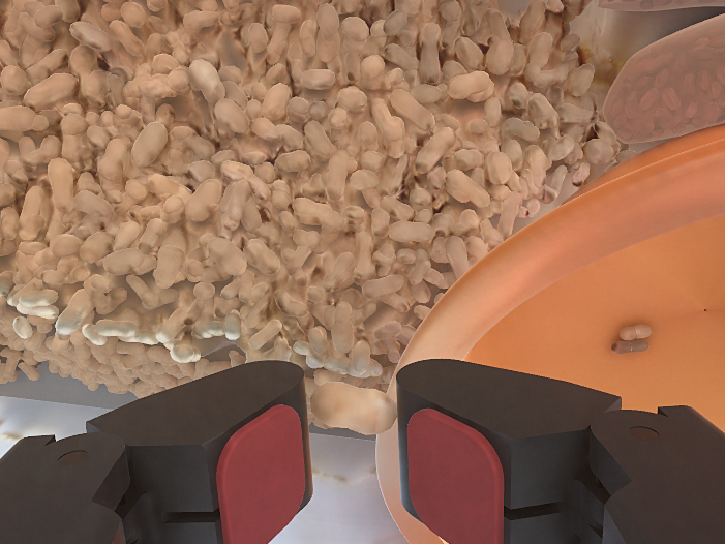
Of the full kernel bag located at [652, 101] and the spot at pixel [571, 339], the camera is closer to the full kernel bag located at [652, 101].
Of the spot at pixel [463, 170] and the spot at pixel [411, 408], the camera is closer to the spot at pixel [411, 408].
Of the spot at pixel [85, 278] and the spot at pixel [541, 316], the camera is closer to the spot at pixel [85, 278].
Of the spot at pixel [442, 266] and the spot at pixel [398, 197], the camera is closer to the spot at pixel [398, 197].
